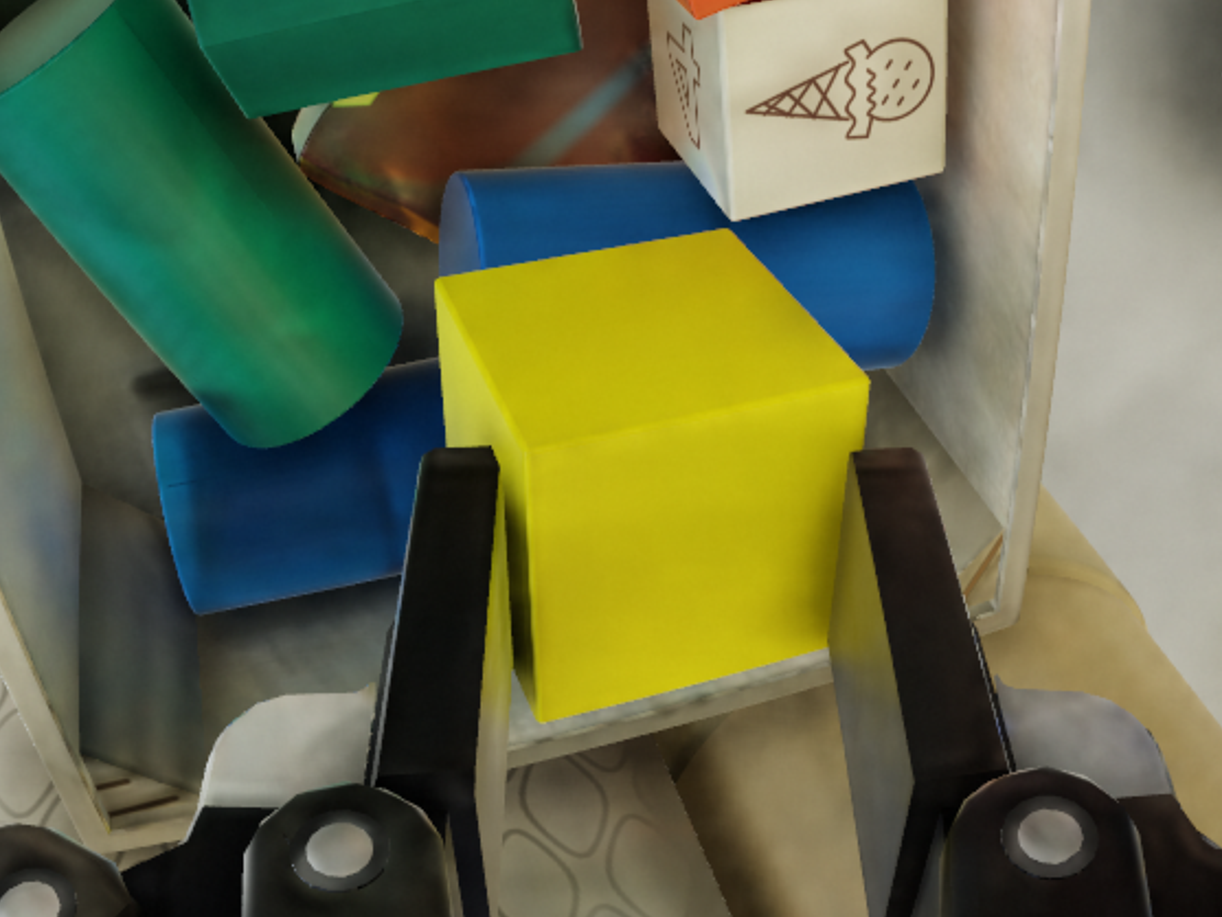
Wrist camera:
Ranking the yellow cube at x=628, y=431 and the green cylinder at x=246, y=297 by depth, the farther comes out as the green cylinder.
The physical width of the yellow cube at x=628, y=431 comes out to 3 centimetres.
